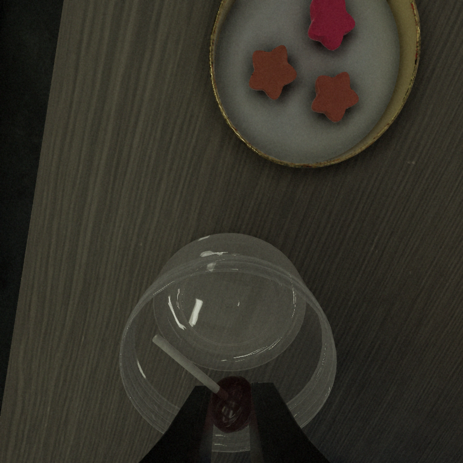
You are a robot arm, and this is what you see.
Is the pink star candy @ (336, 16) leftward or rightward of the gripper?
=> right
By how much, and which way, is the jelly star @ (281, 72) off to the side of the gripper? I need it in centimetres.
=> 2.1 to the right
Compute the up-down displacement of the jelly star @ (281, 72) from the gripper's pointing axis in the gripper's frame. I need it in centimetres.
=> 13.5 up
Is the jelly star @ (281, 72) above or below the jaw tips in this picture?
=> above
